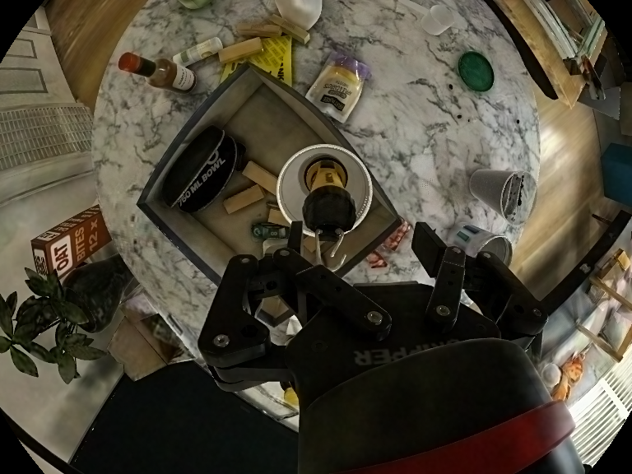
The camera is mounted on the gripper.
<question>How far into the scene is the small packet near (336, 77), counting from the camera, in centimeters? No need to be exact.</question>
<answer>33</answer>
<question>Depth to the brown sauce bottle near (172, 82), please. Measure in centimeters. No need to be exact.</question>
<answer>29</answer>
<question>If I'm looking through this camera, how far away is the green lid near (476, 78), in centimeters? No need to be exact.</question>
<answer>34</answer>
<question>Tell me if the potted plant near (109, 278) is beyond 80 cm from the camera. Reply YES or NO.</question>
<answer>NO</answer>
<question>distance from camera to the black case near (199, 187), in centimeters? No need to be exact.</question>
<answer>40</answer>
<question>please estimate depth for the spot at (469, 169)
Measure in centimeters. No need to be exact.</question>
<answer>41</answer>
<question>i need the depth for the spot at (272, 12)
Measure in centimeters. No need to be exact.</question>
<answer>31</answer>
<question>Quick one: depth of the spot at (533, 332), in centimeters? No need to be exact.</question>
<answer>7</answer>
